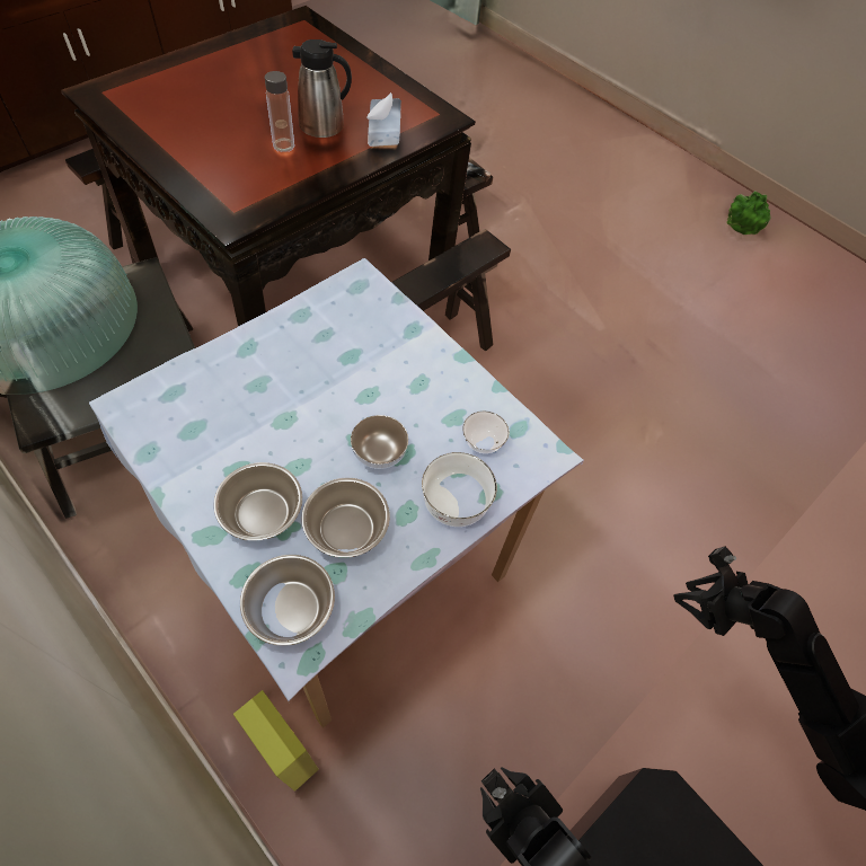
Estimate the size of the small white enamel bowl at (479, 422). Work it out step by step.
True span ≈ 10.0 cm
Opposite edges: (466, 440), (505, 421)
Apparent span = √((505 − 466)² + (440 − 421)²) = 43 px
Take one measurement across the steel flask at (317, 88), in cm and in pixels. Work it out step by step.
True span ≈ 16.0 cm
Opposite edges: (297, 90), (350, 85)
Apparent span = √((350 − 297)² + (90 − 85)²) = 53 px
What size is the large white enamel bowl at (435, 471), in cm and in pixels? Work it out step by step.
True span ≈ 16.2 cm
Opposite edges: (421, 489), (497, 489)
Apparent span = 497 − 421 = 76 px
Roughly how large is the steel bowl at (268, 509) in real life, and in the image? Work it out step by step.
True span ≈ 18.0 cm
Opposite edges: (217, 521), (298, 481)
Apparent span = √((298 − 217)² + (521 − 481)²) = 90 px
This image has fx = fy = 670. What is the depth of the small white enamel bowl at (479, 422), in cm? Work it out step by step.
Depth = focal length × true span ÷ apparent span = 670 × 10.0 ÷ 43 = 155.8 cm
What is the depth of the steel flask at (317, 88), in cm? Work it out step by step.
Depth = focal length × true span ÷ apparent span = 670 × 16.0 ÷ 53 = 202.3 cm
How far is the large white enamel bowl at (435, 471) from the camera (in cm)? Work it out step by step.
Depth = focal length × true span ÷ apparent span = 670 × 16.2 ÷ 76 = 142.8 cm
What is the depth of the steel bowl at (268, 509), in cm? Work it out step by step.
Depth = focal length × true span ÷ apparent span = 670 × 18.0 ÷ 90 = 134.0 cm
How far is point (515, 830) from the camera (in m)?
0.903
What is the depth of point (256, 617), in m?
1.316
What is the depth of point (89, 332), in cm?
202.1
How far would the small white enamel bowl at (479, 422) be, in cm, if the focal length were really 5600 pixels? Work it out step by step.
Depth = focal length × true span ÷ apparent span = 5600 × 10.0 ÷ 43 = 1302.3 cm
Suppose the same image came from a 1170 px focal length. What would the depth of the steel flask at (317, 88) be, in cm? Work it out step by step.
Depth = focal length × true span ÷ apparent span = 1170 × 16.0 ÷ 53 = 353.2 cm
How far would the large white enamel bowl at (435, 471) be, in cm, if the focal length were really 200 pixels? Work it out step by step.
Depth = focal length × true span ÷ apparent span = 200 × 16.2 ÷ 76 = 42.6 cm
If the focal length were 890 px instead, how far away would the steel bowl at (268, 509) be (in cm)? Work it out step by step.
Depth = focal length × true span ÷ apparent span = 890 × 18.0 ÷ 90 = 178.0 cm
